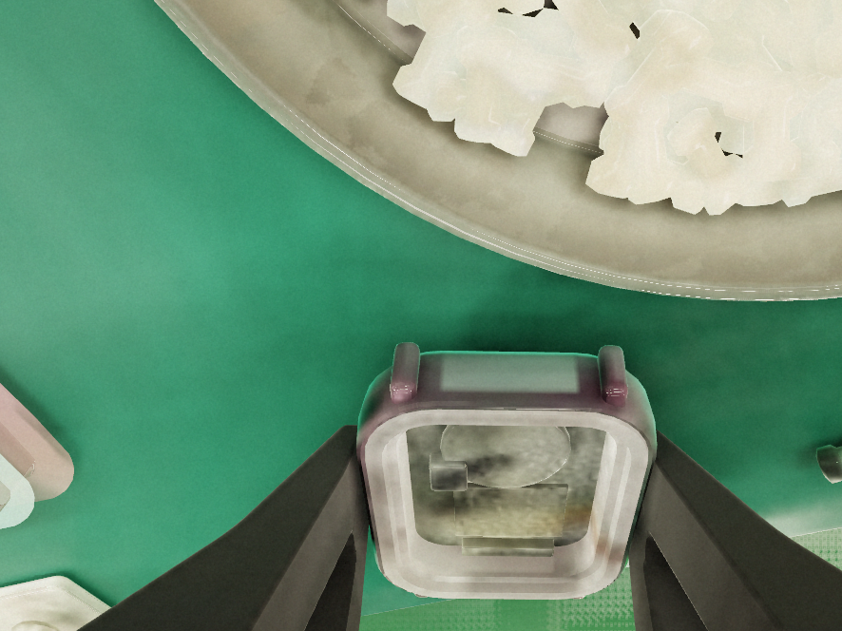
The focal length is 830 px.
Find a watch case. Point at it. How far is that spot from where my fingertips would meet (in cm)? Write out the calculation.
Where the fingertips would meet: pixel (499, 461), depth ≈ 11.6 cm
Watch case: pixel (467, 504), depth ≈ 11.4 cm
Forward = object depth − fingertip depth = 11.4 − 11.6 = -0.2 cm
Right of the fingertips ≈ -0.4 cm
Down from the fingertips ≈ 0.6 cm
Straight-line distance = √(forward² + right² + down²) = √((-0.2)² + (-0.4)² + 0.6²) = 0.7 cm
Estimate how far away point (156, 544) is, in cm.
14.9
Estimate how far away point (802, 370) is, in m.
0.116
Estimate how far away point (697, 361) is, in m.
0.115
